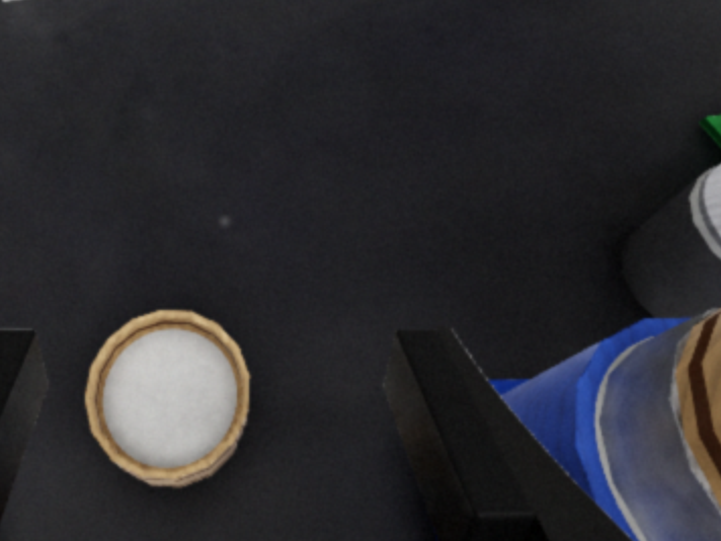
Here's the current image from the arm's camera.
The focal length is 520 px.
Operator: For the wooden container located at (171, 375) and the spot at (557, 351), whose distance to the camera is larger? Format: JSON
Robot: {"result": "spot at (557, 351)"}
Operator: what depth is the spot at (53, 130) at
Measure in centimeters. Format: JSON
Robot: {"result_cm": 31.0}
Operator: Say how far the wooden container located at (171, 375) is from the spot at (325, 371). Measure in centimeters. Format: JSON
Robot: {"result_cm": 8.4}
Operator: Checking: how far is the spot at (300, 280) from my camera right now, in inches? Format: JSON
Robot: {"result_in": 12.1}
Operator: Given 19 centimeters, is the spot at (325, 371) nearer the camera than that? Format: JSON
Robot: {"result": false}
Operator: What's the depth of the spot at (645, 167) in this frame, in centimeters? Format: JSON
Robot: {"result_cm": 40.6}
